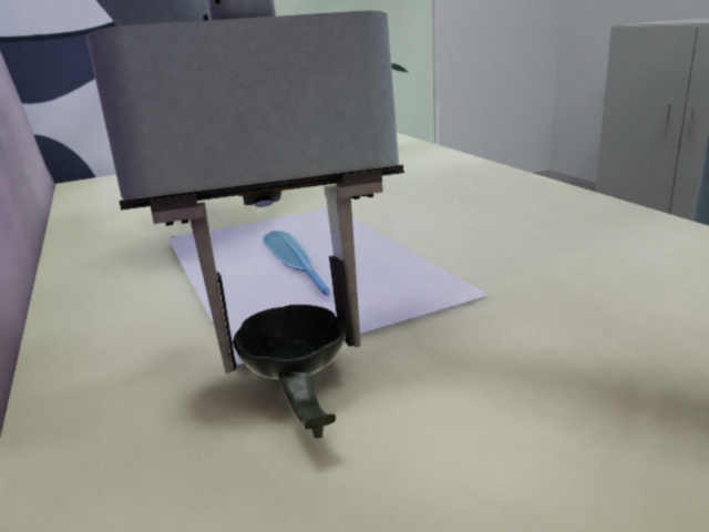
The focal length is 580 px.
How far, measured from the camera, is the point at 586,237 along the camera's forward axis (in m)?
0.542

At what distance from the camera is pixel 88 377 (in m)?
0.377

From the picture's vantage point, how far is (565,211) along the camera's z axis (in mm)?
616

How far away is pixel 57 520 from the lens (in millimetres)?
266

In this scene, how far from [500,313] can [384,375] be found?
112 mm

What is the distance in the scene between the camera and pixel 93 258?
22.86 inches

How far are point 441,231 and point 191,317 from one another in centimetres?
26.7

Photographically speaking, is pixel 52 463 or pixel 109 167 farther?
pixel 109 167

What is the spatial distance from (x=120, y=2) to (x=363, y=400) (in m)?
0.493

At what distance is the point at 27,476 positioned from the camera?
0.967 feet

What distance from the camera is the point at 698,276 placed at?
1.482ft

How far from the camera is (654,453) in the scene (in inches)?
10.99

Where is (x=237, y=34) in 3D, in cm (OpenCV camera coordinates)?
(-5.9, -11.7, 29.2)

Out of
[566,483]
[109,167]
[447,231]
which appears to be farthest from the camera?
[109,167]

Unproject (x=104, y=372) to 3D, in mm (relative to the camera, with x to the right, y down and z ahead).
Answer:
(-165, 71, 381)

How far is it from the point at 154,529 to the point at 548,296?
0.312m

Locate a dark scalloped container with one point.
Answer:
(271, 348)

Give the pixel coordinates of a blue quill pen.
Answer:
(297, 254)
